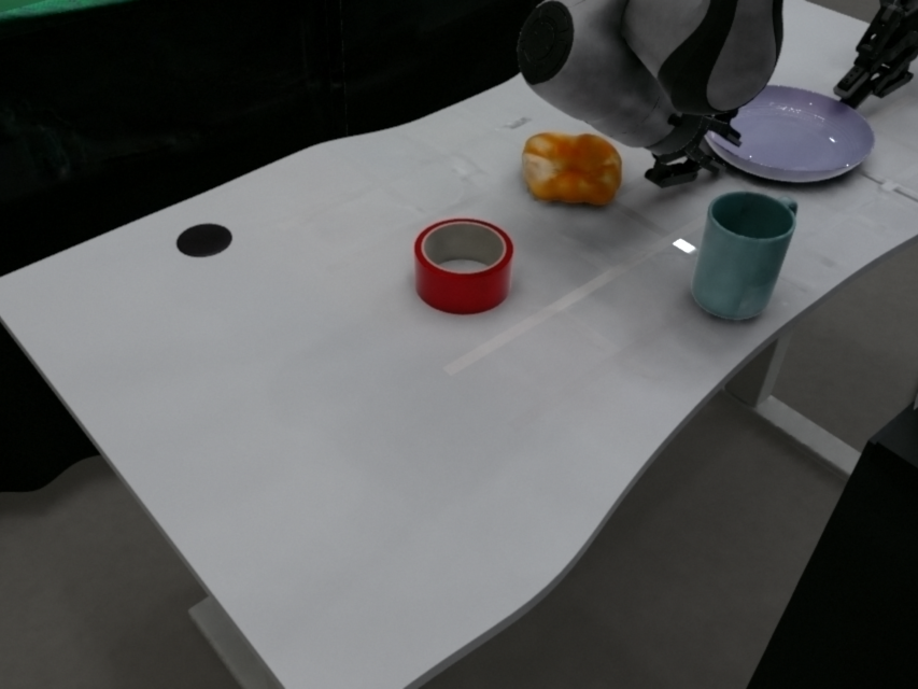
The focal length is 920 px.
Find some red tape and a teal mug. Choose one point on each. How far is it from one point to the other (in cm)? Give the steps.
Red tape: pixel (454, 235), depth ≈ 92.2 cm
Teal mug: pixel (748, 247), depth ≈ 80.8 cm
Difference in the image plane ≈ 25.4 cm
Depth difference = 92.2 - 80.8 = 11.4 cm
Total distance = sqrt(difference in the image plane^2 + depth difference^2) = sqrt(25.4^2 + 11.4^2) = 27.8 cm
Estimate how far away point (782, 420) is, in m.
1.677
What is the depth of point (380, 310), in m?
0.888
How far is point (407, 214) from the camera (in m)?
1.003
